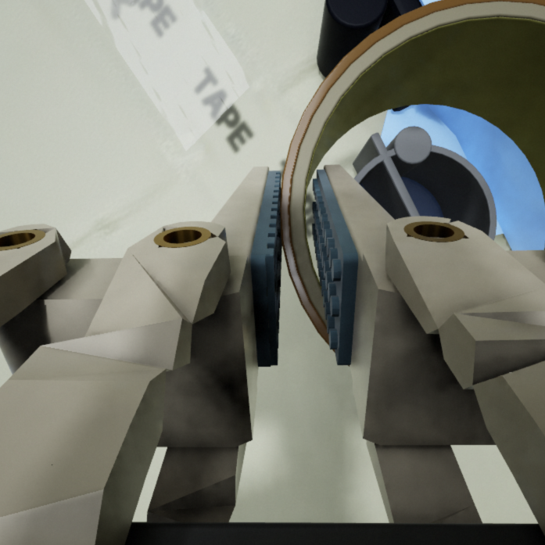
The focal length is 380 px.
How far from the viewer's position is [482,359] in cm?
2.3

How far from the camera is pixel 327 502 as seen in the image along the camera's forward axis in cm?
21.6

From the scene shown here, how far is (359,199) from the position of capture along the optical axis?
0.07m

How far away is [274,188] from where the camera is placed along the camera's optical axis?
8.1 centimetres

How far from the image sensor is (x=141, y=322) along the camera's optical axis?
0.03 m

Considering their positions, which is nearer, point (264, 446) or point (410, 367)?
point (410, 367)

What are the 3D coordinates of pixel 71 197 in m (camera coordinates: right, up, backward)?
(-0.113, 0.042, -0.217)

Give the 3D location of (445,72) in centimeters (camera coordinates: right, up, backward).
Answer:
(5.0, 5.8, -11.0)

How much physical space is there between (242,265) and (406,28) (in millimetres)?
77

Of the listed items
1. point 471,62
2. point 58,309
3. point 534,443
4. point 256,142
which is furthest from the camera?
point 256,142

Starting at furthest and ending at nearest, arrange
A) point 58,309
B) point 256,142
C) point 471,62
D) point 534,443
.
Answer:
point 256,142
point 471,62
point 58,309
point 534,443

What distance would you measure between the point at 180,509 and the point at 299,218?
0.06 m

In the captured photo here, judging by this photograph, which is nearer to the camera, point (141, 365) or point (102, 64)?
point (141, 365)

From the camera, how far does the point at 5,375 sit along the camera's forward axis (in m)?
0.22

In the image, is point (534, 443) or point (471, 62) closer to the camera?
point (534, 443)

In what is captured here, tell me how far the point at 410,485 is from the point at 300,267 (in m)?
0.05

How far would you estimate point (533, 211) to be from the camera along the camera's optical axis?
0.17m

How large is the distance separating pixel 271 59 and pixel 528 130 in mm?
141

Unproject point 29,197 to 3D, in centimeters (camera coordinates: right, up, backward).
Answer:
(-13.8, 4.2, -21.8)

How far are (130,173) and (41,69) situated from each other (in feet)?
0.25

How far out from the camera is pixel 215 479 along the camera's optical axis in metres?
0.04

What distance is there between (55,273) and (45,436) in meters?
0.03

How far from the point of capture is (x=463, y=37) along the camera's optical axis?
0.303 ft
